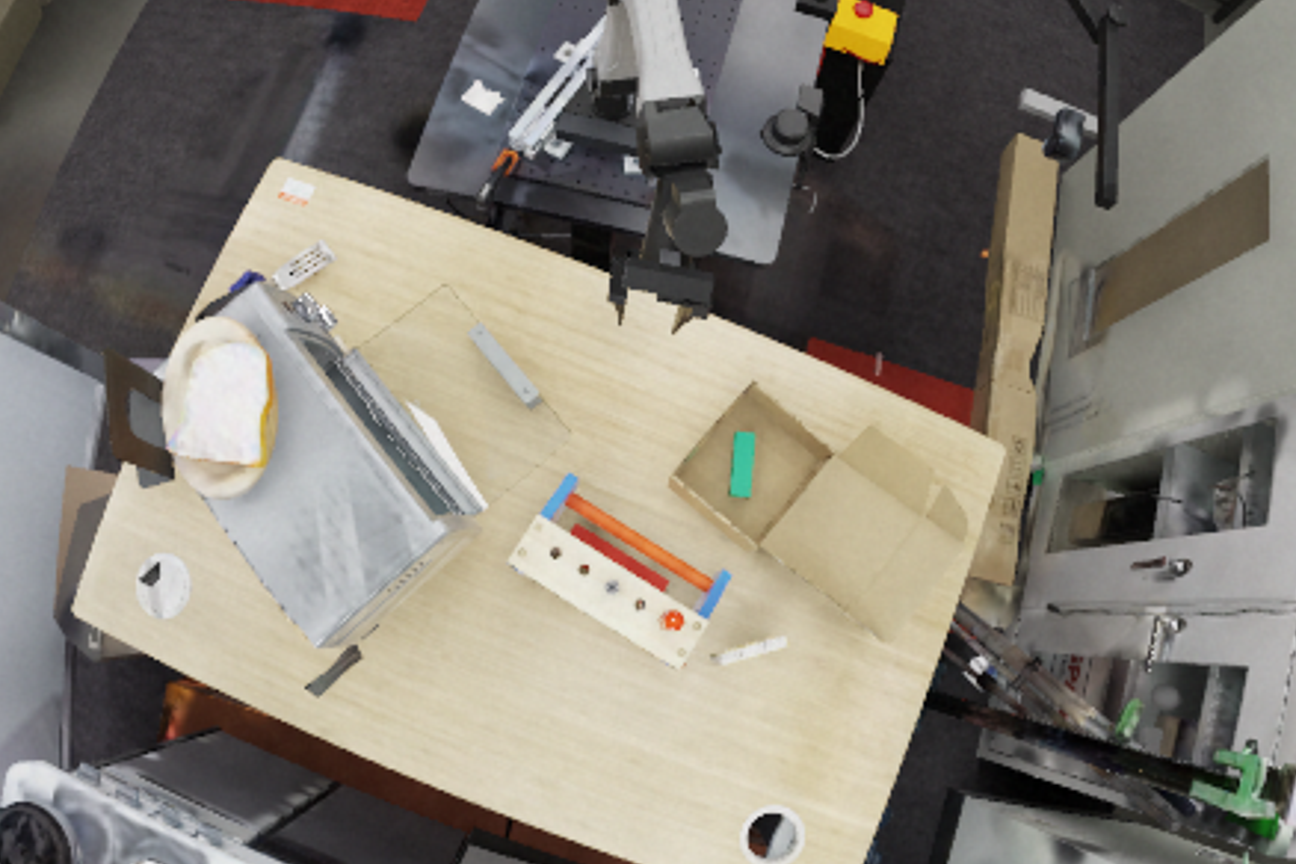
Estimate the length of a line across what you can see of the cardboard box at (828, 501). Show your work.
Physical size ≈ 37.7 cm
Edge pixels: (716, 423), (939, 579)
Apparent size = √((939 - 716)² + (579 - 423)²) = 272 px
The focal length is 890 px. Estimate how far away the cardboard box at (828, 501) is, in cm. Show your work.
Depth = focal length · physical size / apparent size = 890 · 37.7 / 272 = 123.4 cm
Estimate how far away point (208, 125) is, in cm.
185.5
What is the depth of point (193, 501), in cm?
109.6
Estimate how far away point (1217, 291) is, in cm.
144.9
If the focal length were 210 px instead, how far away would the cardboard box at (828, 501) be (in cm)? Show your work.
Depth = focal length · physical size / apparent size = 210 · 37.7 / 272 = 29.1 cm
